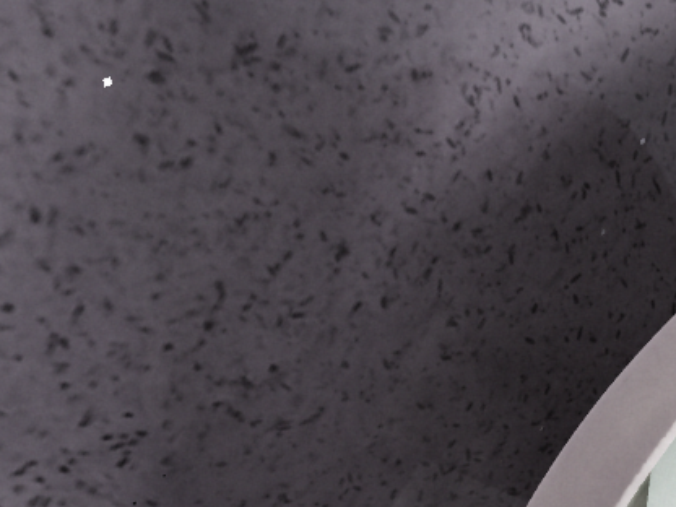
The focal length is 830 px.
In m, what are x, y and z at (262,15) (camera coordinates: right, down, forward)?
(-0.013, -0.041, 0.148)

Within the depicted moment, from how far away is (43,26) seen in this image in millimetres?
135

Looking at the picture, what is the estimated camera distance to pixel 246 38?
14.8 cm

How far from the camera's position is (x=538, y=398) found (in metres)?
0.202

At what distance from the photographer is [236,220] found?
15.6 centimetres

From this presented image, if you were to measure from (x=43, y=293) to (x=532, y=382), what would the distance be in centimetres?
11.4

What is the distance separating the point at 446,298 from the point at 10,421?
8.9 centimetres

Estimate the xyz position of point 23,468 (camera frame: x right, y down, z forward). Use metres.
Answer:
(-0.055, 0.038, 0.151)

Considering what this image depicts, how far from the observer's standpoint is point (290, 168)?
0.518 feet

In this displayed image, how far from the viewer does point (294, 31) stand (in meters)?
0.151

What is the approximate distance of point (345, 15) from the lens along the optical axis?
0.507ft

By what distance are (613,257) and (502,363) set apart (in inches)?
1.53

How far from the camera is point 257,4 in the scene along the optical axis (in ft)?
0.484

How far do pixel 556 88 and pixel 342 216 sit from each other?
0.057 m

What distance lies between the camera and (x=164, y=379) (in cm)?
15.8

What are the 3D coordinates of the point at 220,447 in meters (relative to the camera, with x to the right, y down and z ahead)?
(-0.023, 0.039, 0.167)
